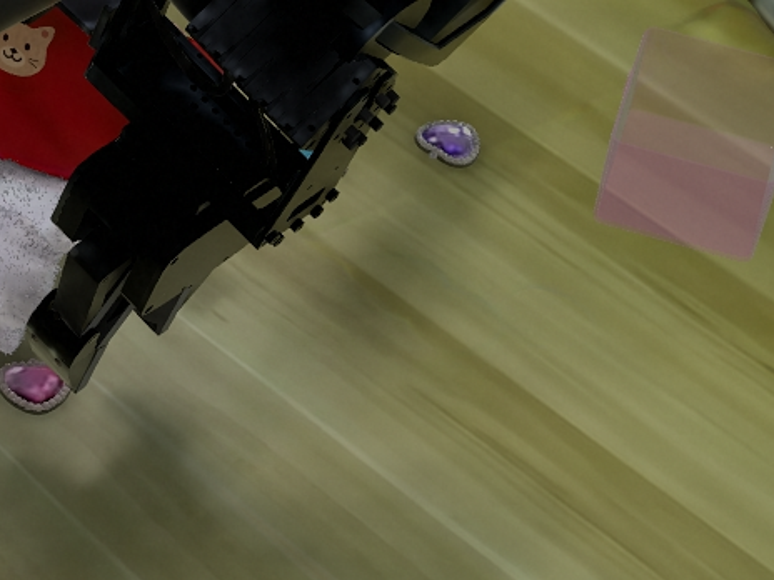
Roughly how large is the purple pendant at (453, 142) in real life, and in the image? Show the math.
True size ≈ 3.3 cm
Endpoints: (420, 127), (478, 154)
Size in the image = √((478 - 420)² + (154 - 127)²) = 64 px
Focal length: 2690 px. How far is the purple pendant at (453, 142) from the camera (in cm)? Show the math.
Distance = focal length × true size / size in the image = 2690 × 3.3 / 64 = 138.7 cm
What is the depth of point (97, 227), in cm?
105.6
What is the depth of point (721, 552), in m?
1.17
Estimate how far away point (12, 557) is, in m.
1.12
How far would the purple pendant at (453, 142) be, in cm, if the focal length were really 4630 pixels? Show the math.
Distance = focal length × true size / size in the image = 4630 × 3.3 / 64 = 238.7 cm
